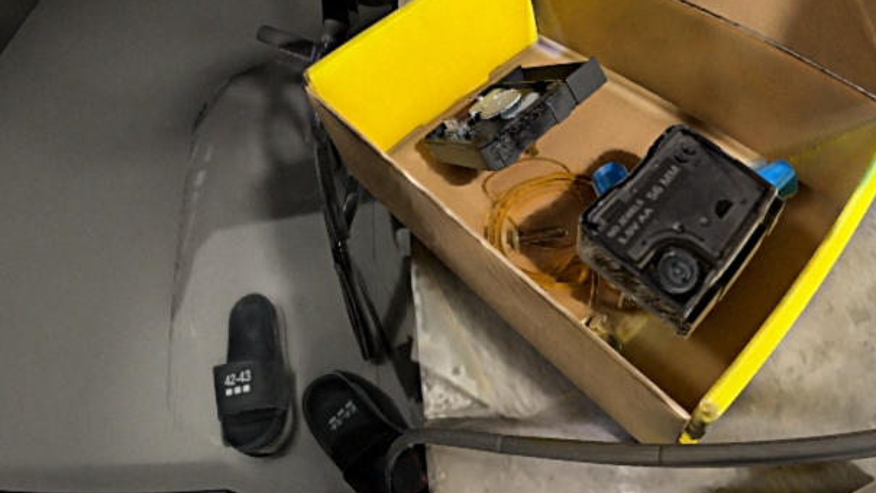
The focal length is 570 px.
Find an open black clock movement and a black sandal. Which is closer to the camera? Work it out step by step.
Open black clock movement: pixel (456, 145), depth ≈ 20.6 cm
Black sandal: pixel (264, 382), depth ≈ 75.1 cm
Depths: 20.6 < 75.1
Closer to the camera: open black clock movement
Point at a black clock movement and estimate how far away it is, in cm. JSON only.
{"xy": [637, 228], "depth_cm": 15.6}
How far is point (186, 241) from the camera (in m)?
1.038
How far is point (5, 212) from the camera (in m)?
1.311
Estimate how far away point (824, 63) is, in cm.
15.1
